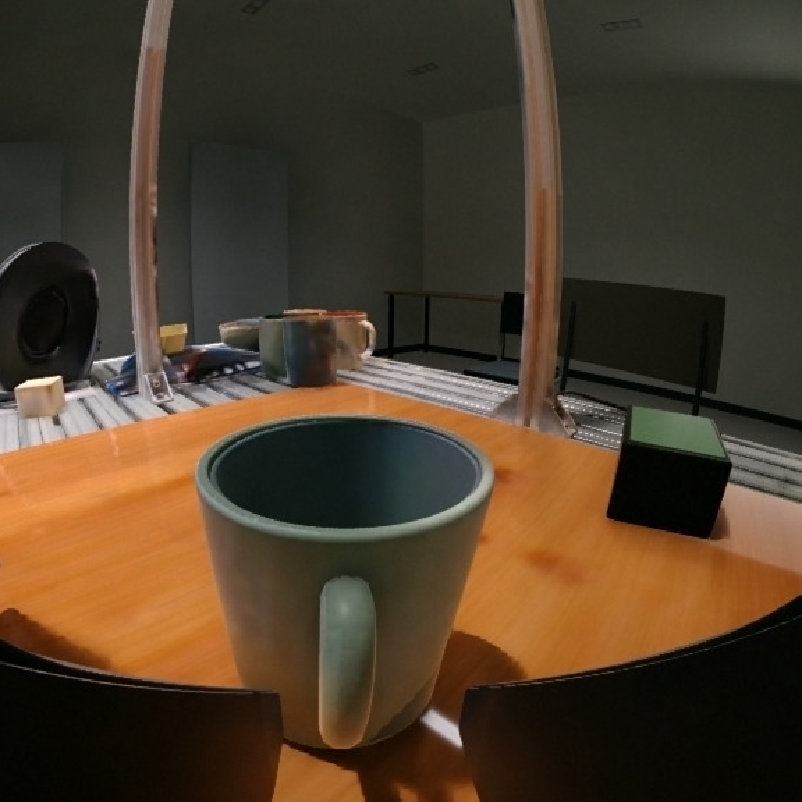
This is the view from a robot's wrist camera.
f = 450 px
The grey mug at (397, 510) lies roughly 9.6 cm from the fingertips.
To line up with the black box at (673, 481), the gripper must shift right.
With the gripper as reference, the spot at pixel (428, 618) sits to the right.
